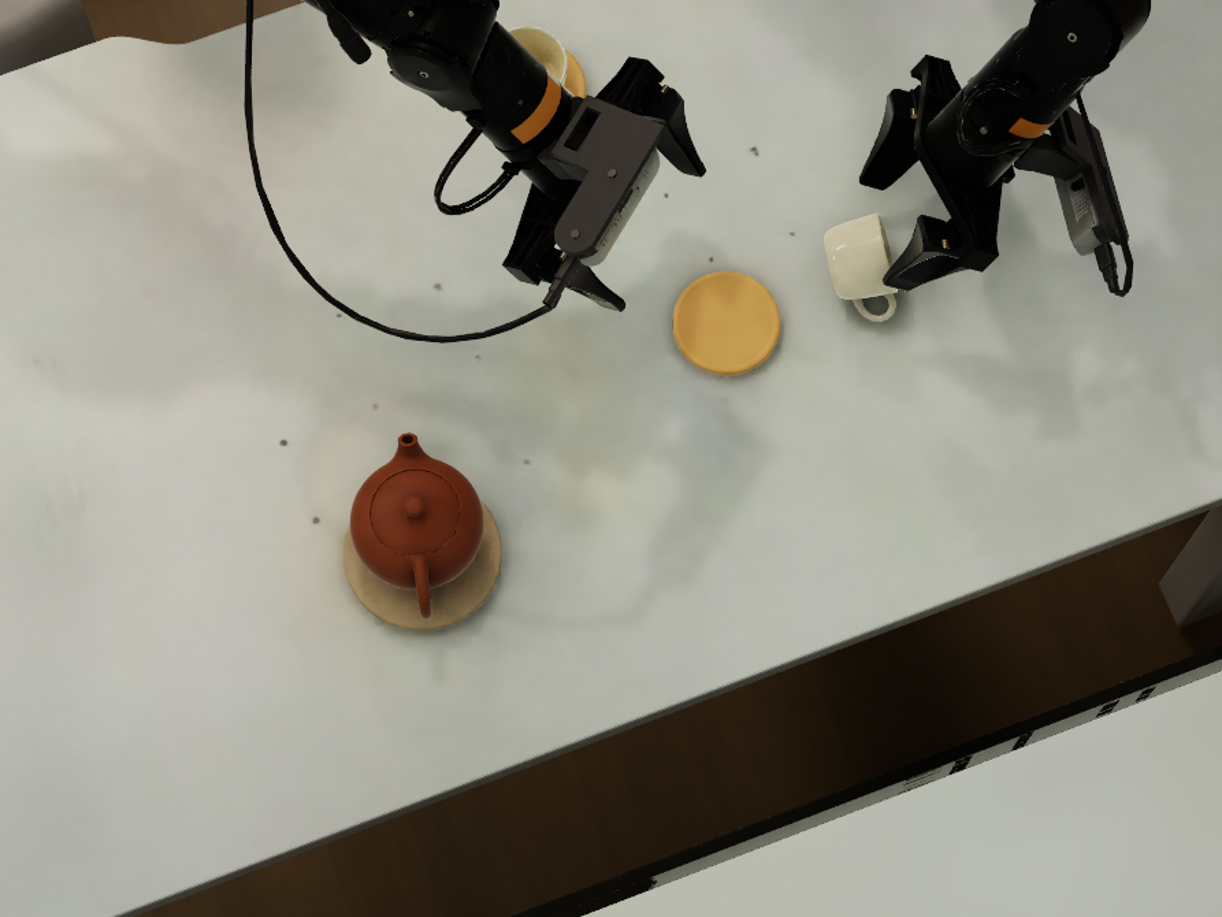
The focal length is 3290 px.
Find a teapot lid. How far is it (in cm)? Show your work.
Pixel: (416, 498)
Opposite edges: (370, 513), (458, 513)
Size in pixels = 458 - 370 = 88 px
Real size ≈ 5.7 cm
Distance = focal length × real size / size in pixels = 3290 × 5.7 / 88 = 213.1 cm
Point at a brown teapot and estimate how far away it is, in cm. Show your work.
Pixel: (439, 567)
Opposite edges: (364, 481), (467, 566)
Size in pixels = √((467 - 364)² + (566 - 481)²) = 134 px
Real size ≈ 8.7 cm
Distance = focal length × real size / size in pixels = 3290 × 8.7 / 134 = 213.6 cm
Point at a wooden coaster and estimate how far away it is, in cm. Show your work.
Pixel: (725, 312)
Opposite edges: (671, 323), (780, 323)
Size in pixels = 780 - 671 = 109 px
Real size ≈ 7.3 cm
Distance = focal length × real size / size in pixels = 3290 × 7.3 / 109 = 220.3 cm
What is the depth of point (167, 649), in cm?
218.4
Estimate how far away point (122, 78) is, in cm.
230.6
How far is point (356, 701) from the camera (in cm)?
217.1
